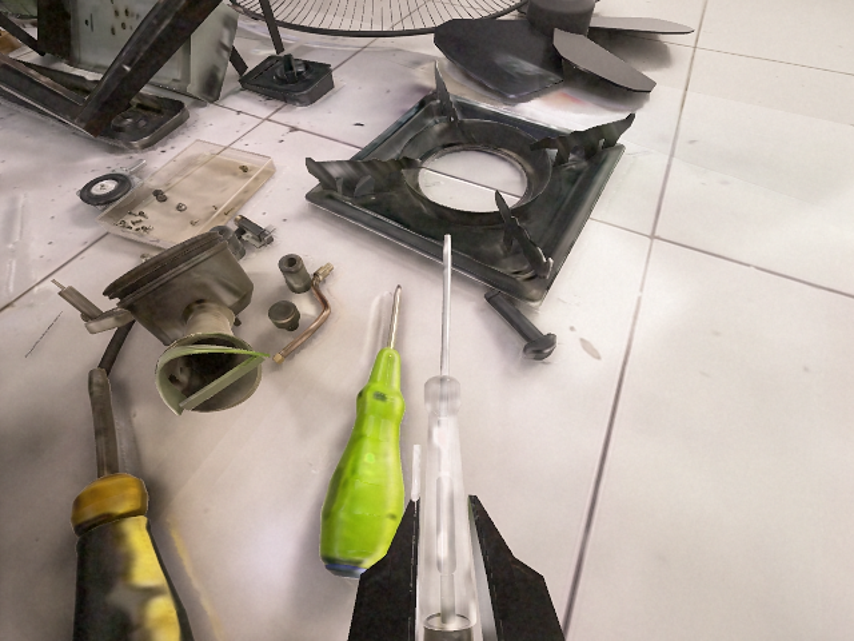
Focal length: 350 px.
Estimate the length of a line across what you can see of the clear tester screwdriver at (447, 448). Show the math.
True size ≈ 13.1 cm
Edge pixels: (447, 235), (447, 629)
Size in pixels = 629 − 235 = 394 px
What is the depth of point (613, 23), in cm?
47.0
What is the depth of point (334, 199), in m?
0.30
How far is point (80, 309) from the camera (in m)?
0.18
